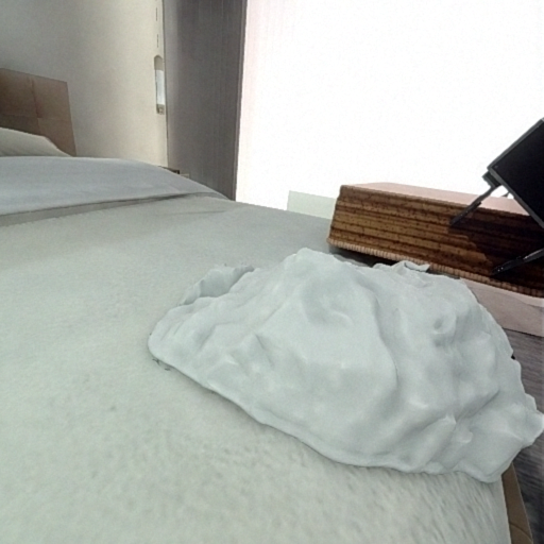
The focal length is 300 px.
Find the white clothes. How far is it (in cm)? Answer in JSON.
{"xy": [389, 364], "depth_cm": 20.5}
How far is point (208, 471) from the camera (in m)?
0.211
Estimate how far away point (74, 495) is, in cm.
18.7
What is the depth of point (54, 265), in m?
0.472
